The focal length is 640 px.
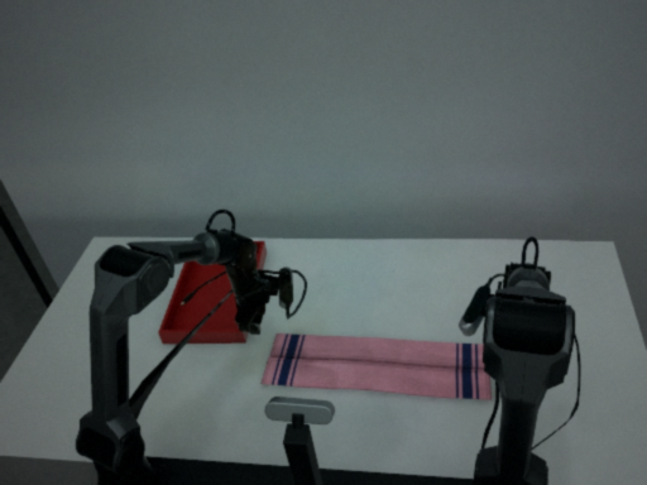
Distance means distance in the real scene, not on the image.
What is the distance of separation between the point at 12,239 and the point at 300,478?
152.3 centimetres

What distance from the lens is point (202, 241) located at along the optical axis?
3.586 ft

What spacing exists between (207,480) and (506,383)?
61.1 cm

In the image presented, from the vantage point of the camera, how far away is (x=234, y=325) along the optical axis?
1.48 meters

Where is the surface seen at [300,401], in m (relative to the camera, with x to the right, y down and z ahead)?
(-0.031, 0.208, 0.840)

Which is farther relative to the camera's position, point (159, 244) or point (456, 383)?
point (456, 383)

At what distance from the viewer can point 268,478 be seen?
109.4 centimetres

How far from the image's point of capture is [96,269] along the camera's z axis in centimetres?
95.4

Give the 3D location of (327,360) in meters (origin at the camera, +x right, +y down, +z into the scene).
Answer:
(0.009, 0.251, 1.362)

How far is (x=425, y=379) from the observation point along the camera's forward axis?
50.96 inches

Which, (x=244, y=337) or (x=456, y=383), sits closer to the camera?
(x=456, y=383)

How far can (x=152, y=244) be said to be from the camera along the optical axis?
1008 millimetres

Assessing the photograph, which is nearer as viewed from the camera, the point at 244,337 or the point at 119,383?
the point at 119,383

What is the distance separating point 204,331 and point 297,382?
0.25 metres

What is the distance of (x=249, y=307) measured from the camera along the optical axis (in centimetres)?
126.9

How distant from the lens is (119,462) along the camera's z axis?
0.97m

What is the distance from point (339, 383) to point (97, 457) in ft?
1.65
